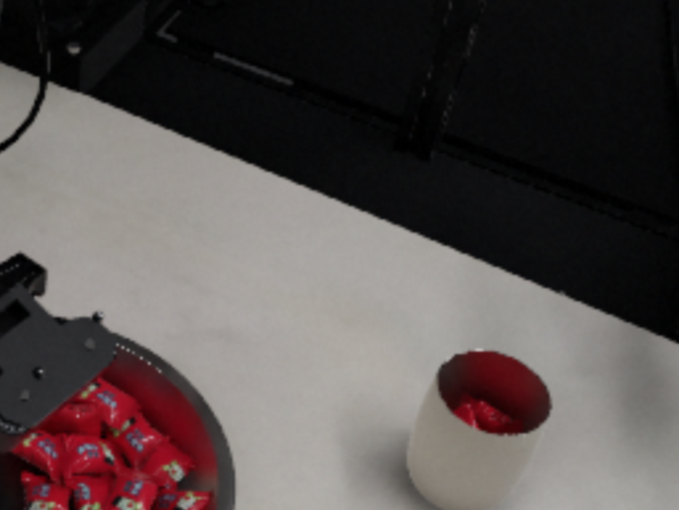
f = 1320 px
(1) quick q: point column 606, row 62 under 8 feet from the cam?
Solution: Yes.
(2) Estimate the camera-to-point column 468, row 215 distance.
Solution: 3.3 feet.
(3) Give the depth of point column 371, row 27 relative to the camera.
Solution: 4.0 feet.
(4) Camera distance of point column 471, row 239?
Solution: 3.3 feet.
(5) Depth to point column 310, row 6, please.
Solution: 4.0 feet.
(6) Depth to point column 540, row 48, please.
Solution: 4.1 feet.
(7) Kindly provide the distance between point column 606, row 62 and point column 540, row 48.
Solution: 0.2 feet.
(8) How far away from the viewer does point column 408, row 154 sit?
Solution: 3.5 feet.
